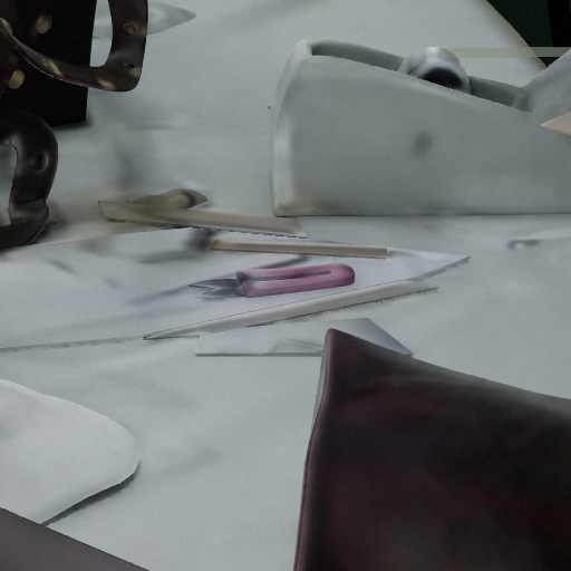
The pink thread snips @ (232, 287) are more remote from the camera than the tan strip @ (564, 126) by 17.4 cm.
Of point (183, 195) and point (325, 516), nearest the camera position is point (325, 516).
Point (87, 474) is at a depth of 98.8 cm.
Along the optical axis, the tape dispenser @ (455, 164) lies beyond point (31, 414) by 27.8 cm.
